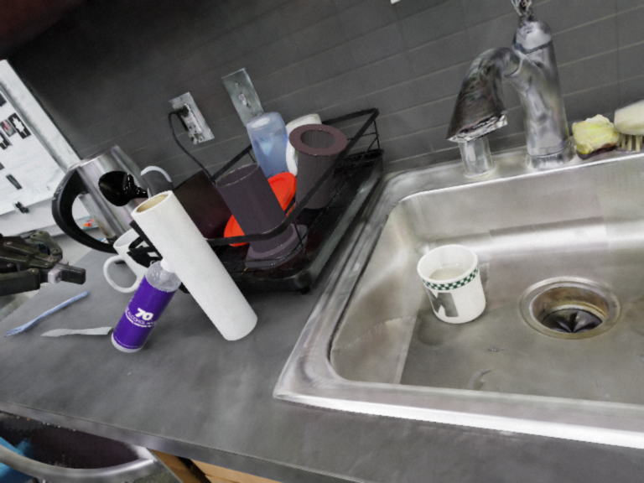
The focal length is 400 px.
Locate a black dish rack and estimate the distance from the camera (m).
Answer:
(342, 155), 0.588 m

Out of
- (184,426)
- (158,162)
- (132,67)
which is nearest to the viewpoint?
(184,426)

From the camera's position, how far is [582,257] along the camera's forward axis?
57.7 cm

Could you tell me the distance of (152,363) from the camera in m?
0.558

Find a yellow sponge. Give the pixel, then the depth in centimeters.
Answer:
(605, 138), 53.3 centimeters

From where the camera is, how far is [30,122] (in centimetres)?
138.7

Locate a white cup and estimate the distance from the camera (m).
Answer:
(450, 297), 0.539 m

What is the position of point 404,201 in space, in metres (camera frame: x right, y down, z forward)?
(0.138, -0.067, 0.669)

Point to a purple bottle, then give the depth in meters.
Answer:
(148, 308), 0.542 meters

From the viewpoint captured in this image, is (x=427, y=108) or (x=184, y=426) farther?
(x=427, y=108)

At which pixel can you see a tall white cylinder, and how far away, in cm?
(173, 221), 44.2 cm

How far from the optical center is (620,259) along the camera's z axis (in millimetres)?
548

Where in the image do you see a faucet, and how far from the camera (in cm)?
(553, 159), 55.9 cm

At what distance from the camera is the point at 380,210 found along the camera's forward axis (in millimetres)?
660

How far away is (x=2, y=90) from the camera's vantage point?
1.339 m

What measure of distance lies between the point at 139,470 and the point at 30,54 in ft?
3.351

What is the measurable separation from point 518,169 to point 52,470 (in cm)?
81.6

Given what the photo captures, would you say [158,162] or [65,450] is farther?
[158,162]

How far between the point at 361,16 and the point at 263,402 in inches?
24.46

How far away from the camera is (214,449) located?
0.394 metres

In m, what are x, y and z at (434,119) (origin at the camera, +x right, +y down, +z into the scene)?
(0.208, -0.225, 0.737)

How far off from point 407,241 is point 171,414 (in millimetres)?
448

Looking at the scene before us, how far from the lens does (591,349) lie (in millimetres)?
465
